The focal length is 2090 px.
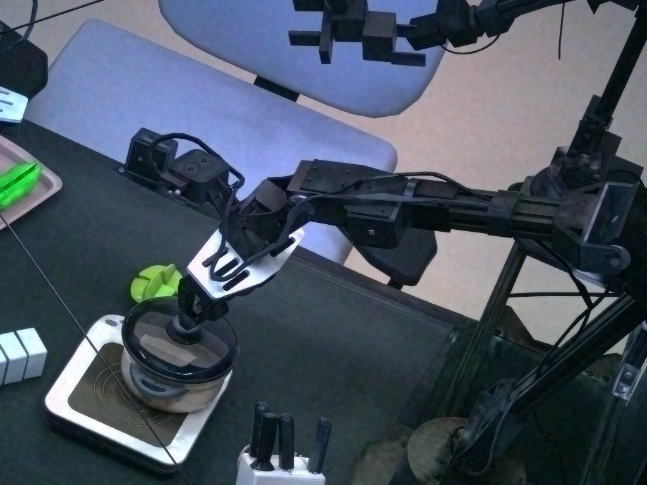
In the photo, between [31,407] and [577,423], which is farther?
[577,423]

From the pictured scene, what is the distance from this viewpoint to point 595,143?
2415mm

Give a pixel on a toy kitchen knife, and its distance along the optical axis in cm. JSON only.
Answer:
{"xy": [288, 443], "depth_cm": 195.5}

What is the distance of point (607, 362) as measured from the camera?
7.862 ft

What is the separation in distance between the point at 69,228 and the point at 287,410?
1.099 feet

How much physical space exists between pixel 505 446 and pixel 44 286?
0.57 metres

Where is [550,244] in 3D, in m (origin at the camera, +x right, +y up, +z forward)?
(0.271, -0.002, 2.490)

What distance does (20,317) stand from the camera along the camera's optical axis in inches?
86.82

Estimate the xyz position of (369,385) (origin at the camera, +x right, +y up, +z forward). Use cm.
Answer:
(5.1, -15.6, 226.8)

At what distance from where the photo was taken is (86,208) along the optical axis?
2361mm

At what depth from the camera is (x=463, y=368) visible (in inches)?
90.54

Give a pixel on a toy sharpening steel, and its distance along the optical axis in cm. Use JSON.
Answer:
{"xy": [263, 445], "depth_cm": 194.9}

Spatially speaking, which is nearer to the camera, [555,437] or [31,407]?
[31,407]

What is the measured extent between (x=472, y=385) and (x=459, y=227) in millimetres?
480

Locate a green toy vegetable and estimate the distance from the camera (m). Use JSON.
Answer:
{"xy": [12, 196], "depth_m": 2.315}

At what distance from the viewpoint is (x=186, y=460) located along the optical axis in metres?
2.12

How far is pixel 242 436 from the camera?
2.16 meters

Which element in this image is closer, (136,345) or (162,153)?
(136,345)

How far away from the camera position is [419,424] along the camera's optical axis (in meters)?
2.25

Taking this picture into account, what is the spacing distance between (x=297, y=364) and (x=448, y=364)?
180 millimetres
